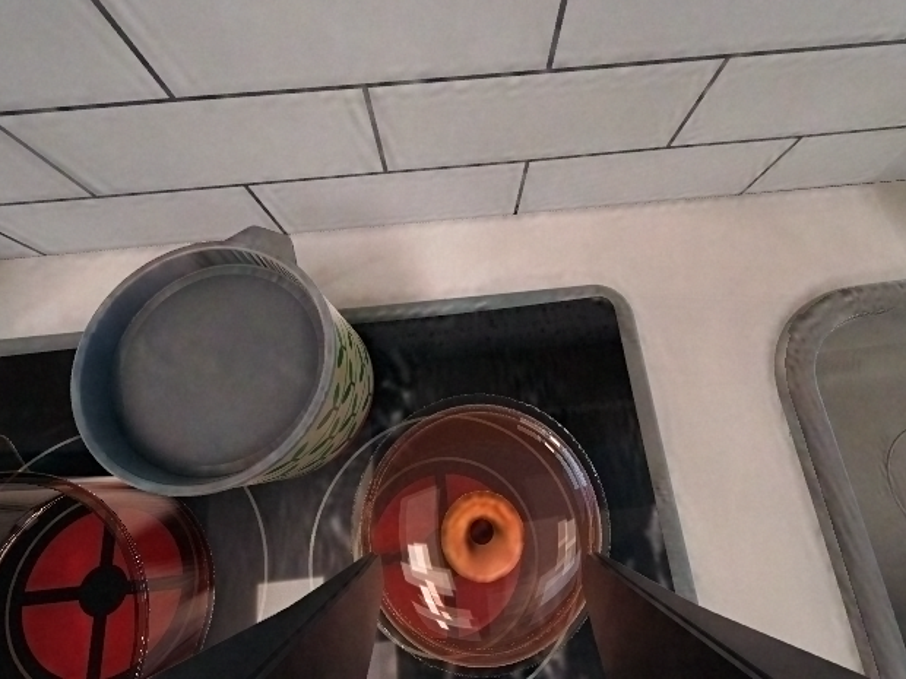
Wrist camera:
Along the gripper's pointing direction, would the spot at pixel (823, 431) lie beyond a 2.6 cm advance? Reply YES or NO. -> YES
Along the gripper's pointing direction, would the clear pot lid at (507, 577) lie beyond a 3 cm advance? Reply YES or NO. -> NO
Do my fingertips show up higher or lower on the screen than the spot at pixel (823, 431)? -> The fingertips are lower in the picture.
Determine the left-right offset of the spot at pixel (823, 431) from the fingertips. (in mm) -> About 126 mm to the right, I think.
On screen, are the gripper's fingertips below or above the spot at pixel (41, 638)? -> In the picture, the gripper's fingertips are above the spot at pixel (41, 638).
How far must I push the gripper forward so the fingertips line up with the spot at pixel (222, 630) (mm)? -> Roughly 15 mm ahead of the tips.
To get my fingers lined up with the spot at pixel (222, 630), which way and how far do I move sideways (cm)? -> It comes to 8.3 cm to the left.
